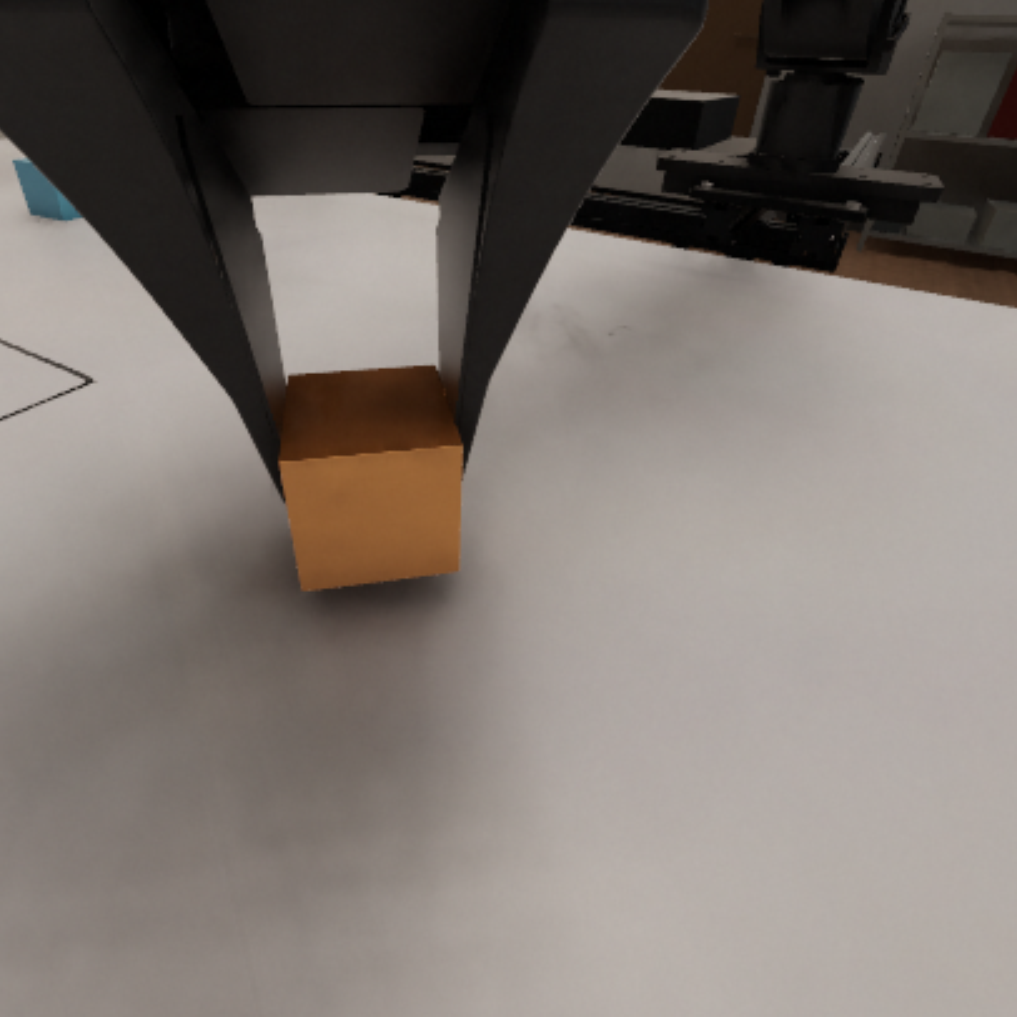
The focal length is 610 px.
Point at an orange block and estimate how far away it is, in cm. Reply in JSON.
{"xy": [382, 474], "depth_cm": 13.6}
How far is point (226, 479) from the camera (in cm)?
19.9
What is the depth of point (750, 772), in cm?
12.4
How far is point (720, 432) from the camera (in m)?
0.24
